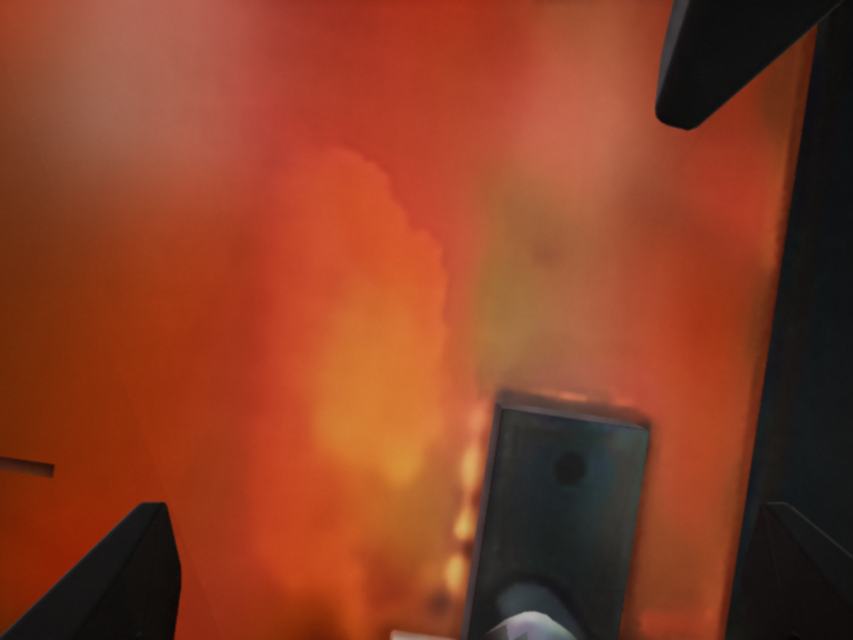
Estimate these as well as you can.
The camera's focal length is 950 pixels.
After a 60 millimeters push forward along its pointing axis, is the end effector still shy of the spot at x=661, y=75? Reply YES or NO.
=> NO
Would a 300 millimeters advance of the TCP along its approach vector fall short of the spot at x=198, y=8? Reply YES or NO.
=> NO
What is the depth gap between the gripper fingertips and the spot at x=495, y=38, along the approach direction only? Use a full sentence.
=> Along where the gripper points, the separation between its tips and the spot at x=495, y=38 is 127 millimeters.
Horizontal alignment with the spot at x=661, y=75 requires moving which way, left or right? Use a full sentence.
=> With the gripper as reference, the spot at x=661, y=75 sits to the right.
